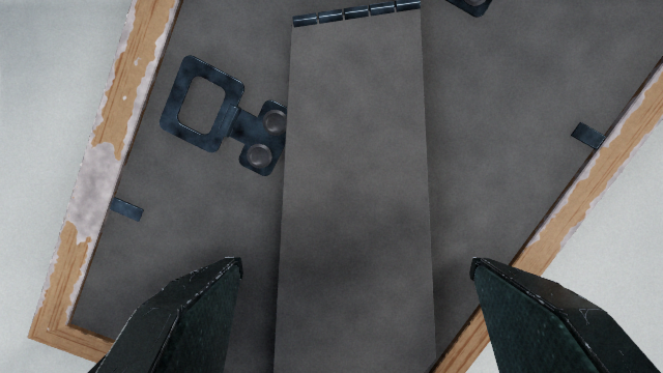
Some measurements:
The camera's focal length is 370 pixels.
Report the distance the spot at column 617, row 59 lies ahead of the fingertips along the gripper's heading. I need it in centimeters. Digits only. 2.0
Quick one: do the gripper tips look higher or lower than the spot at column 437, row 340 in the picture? Higher
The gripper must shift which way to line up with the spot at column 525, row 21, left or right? right
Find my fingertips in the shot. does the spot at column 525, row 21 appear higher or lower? Higher
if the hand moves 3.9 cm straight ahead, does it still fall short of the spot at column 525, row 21 No
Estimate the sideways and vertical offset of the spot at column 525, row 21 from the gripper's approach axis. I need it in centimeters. right: 3.7, then up: 5.2
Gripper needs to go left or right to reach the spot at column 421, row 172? right
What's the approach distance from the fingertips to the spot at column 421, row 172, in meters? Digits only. 0.011
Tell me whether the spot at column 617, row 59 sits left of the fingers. No
